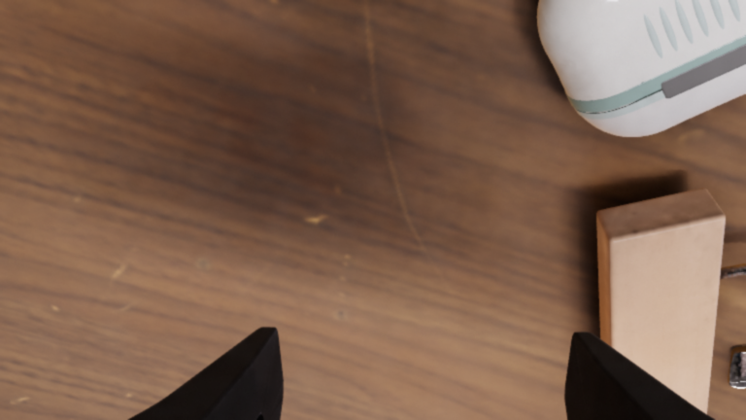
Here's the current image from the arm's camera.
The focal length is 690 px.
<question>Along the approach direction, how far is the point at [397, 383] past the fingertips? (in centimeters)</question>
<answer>8.9 centimetres</answer>
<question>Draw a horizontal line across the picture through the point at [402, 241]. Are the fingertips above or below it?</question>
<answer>Below</answer>
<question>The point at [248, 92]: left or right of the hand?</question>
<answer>Left</answer>
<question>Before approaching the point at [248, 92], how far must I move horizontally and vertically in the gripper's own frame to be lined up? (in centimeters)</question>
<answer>4.4 centimetres to the left, then 2.1 centimetres up</answer>
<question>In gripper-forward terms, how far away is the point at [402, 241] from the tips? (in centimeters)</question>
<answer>8.0 centimetres</answer>
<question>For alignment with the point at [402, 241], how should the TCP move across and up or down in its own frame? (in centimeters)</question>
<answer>0.4 centimetres to the left, then 2.5 centimetres down</answer>
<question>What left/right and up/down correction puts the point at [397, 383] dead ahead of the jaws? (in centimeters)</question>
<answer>0.5 centimetres to the left, then 8.6 centimetres down</answer>
